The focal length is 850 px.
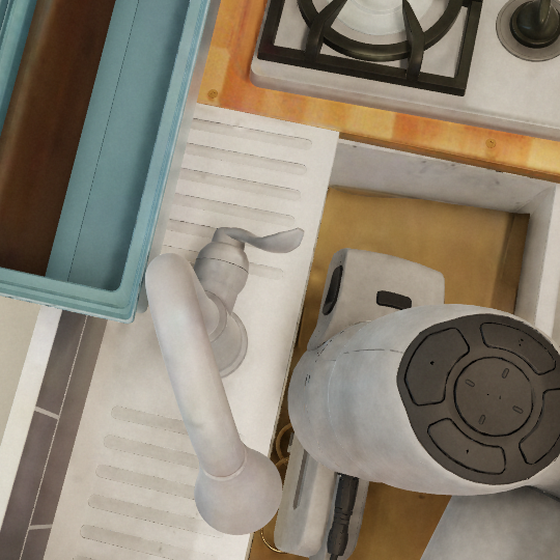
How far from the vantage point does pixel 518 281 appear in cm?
63.2

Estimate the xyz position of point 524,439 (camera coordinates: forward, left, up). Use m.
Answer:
(0.341, -0.096, -0.063)

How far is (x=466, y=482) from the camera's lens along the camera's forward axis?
341 millimetres

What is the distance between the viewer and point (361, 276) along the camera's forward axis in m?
0.497

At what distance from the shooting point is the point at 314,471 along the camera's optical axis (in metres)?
0.505

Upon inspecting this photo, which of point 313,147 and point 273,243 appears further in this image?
point 313,147

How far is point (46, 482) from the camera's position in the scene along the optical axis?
19.23 inches

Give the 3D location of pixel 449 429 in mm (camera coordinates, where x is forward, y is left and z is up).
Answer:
(340, -67, -59)

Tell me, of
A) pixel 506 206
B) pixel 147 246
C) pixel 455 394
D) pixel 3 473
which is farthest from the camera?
pixel 506 206

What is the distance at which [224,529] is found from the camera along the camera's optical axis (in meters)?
0.383

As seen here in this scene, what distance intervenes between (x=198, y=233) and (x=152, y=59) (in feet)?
0.437

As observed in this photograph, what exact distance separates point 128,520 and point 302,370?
14.8cm

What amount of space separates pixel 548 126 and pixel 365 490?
0.262m

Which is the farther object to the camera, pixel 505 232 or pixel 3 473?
pixel 505 232

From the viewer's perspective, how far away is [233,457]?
1.109ft

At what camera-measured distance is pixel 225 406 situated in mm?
329

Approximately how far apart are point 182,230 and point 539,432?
0.298 meters
